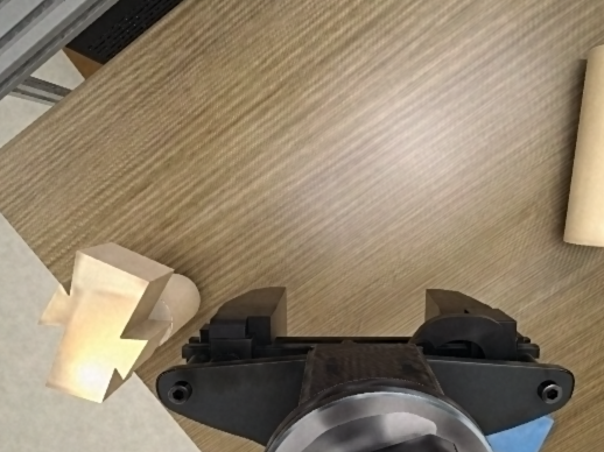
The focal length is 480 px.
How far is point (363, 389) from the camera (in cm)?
7.3
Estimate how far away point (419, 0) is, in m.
0.25
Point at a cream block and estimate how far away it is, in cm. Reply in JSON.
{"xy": [88, 369], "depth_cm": 20.5}
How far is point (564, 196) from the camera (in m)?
0.26
